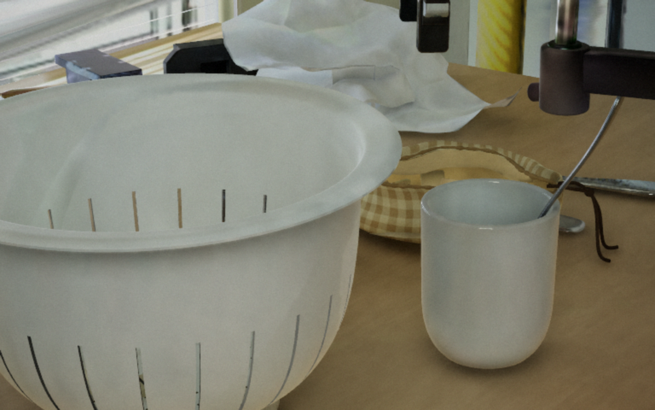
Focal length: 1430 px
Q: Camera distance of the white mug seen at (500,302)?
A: Roughly 82.9 centimetres.
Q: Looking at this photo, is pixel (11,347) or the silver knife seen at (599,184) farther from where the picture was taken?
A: It would be the silver knife seen at (599,184).
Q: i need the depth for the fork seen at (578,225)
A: Around 106.8 centimetres.
